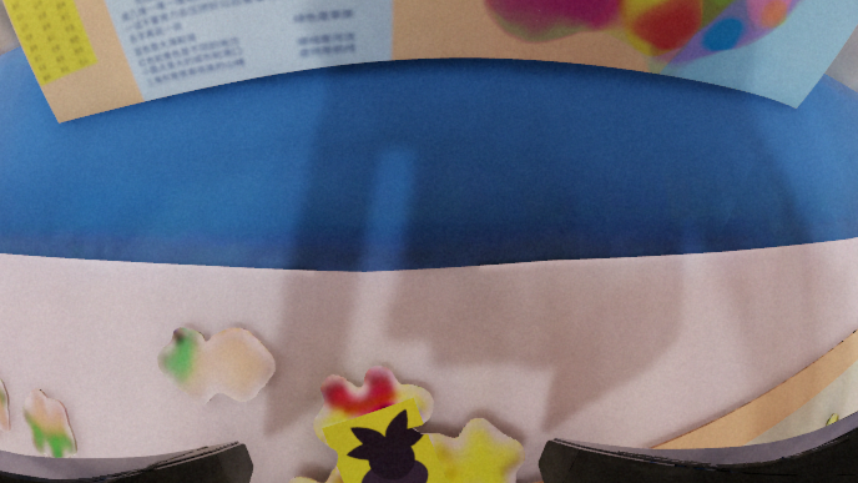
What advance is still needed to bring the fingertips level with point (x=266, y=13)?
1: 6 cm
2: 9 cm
1: 6 cm
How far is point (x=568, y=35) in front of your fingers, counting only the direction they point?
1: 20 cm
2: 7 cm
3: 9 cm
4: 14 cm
2: 7 cm
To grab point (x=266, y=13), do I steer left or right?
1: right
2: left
2: left
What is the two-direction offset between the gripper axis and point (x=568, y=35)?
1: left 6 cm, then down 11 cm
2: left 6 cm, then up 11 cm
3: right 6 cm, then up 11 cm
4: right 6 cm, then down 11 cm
3: right 6 cm, then up 11 cm
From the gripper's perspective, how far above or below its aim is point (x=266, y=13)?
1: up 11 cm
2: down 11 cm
1: up 11 cm
